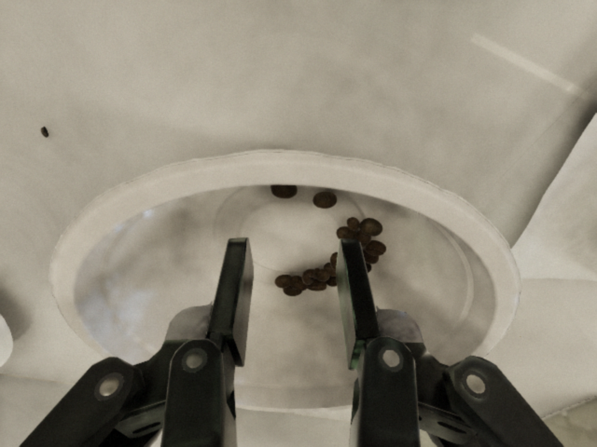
(1) Are the camera and point (x=40, y=81) separated by more than 4 centimeters? (Y/N)
Solution: Y.
(2) How big is the depth gap between the coffee bean at (x=326, y=196) and point (x=128, y=423)? Use a full sentence.
Solution: Subtracting the depth of point (x=128, y=423) from that of the coffee bean at (x=326, y=196) gives 5.8 centimeters.
(3) Verify: point (x=87, y=266) has smaller depth from the camera than point (x=167, y=284). (Y/N)
Solution: Y.
(4) What's the depth of point (x=260, y=267) in this frame? Use a full sentence.
Solution: From where the picture was taken, point (x=260, y=267) is about 17.0 centimeters away.
